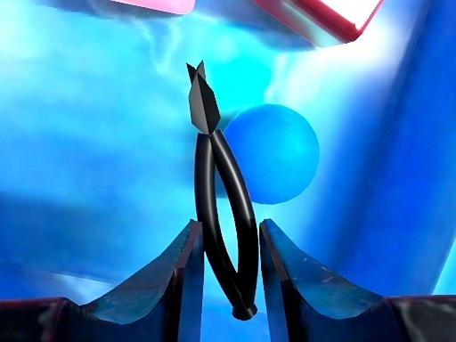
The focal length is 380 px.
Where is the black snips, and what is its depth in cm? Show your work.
Pixel: (206, 164)
Endpoints: (188, 64), (250, 318)
Span in the image = √((250 - 188)² + (318 - 64)²) = 261 px
Real span ≈ 10.2 cm
Depth = focal length × real span / span in the image = 380 × 10.2 / 261 = 14.9 cm
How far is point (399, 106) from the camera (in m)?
0.234
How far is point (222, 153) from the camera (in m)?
0.142
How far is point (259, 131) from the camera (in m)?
0.186
